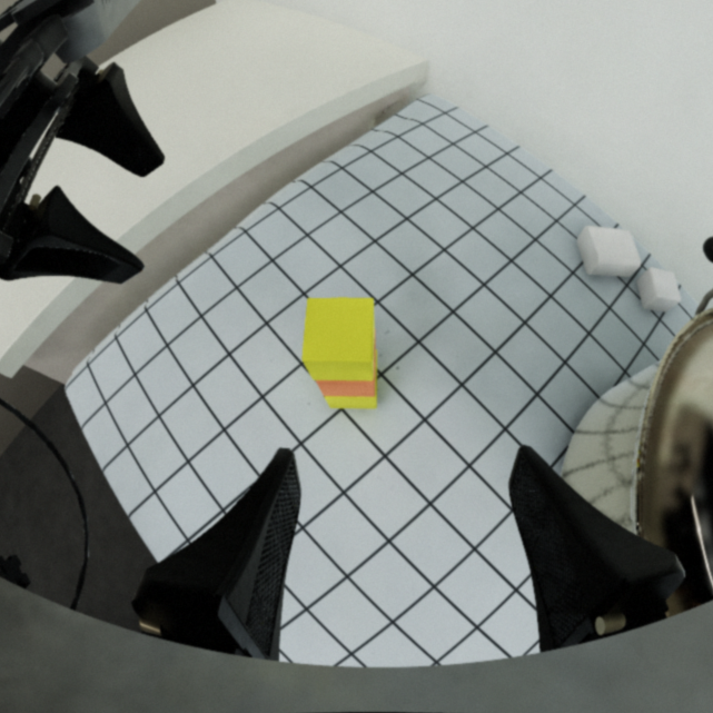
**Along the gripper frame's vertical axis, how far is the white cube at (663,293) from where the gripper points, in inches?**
0.5 in up

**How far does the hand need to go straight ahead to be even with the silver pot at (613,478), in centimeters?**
3.1 cm

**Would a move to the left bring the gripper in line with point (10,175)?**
Yes

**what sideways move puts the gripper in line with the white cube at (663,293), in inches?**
9.6 in right

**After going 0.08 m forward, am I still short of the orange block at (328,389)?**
Yes

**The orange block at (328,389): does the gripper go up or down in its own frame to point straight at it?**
Down

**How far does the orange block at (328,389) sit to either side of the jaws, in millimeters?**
40 mm left

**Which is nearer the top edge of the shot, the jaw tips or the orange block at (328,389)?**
The orange block at (328,389)

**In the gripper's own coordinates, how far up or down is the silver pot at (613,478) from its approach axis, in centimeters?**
4.7 cm down

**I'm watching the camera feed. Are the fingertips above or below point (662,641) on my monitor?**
Above

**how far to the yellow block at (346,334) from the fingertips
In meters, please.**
0.084 m

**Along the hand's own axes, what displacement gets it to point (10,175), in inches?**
6.2 in left; 4.6 in up; 0.8 in forward

